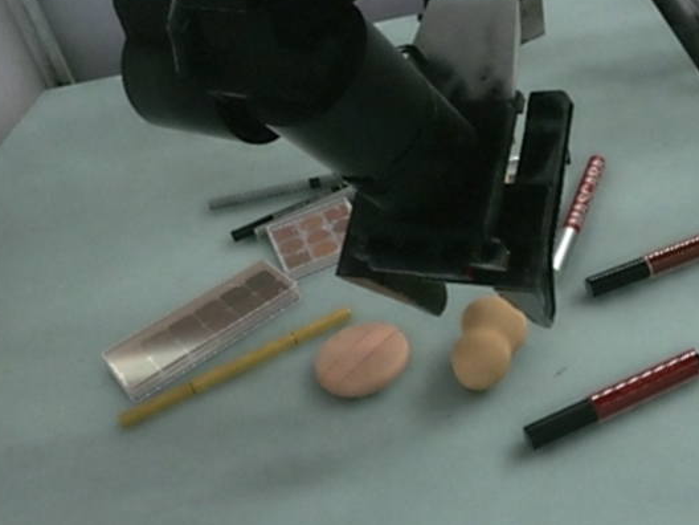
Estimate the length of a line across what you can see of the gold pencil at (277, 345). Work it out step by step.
Real size ≈ 10.7 cm
Opposite edges: (192, 387), (349, 311)
Size in pixels = √((349 - 192)² + (387 - 311)²) = 174 px
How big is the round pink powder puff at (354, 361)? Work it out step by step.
Real size ≈ 5.7 cm
Opposite edges: (316, 377), (406, 341)
Size in pixels = √((406 - 316)² + (377 - 341)²) = 97 px
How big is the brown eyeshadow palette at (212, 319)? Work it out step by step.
Real size ≈ 12.7 cm
Opposite edges: (115, 379), (287, 275)
Size in pixels = √((287 - 115)² + (379 - 275)²) = 201 px
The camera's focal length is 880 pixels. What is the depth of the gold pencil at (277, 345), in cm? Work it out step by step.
Distance = focal length × real size / size in pixels = 880 × 10.7 / 174 = 54.1 cm
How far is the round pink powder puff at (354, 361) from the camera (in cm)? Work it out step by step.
Distance = focal length × real size / size in pixels = 880 × 5.7 / 97 = 51.7 cm
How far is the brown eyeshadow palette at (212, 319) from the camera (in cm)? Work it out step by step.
Distance = focal length × real size / size in pixels = 880 × 12.7 / 201 = 55.6 cm
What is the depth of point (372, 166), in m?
0.355
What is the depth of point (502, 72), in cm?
41.7
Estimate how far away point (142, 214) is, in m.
0.750
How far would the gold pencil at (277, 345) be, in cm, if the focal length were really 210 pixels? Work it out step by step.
Distance = focal length × real size / size in pixels = 210 × 10.7 / 174 = 12.9 cm
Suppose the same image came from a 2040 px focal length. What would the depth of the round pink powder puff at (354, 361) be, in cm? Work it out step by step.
Distance = focal length × real size / size in pixels = 2040 × 5.7 / 97 = 119.9 cm
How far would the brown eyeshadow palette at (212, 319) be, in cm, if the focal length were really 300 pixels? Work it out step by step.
Distance = focal length × real size / size in pixels = 300 × 12.7 / 201 = 19.0 cm
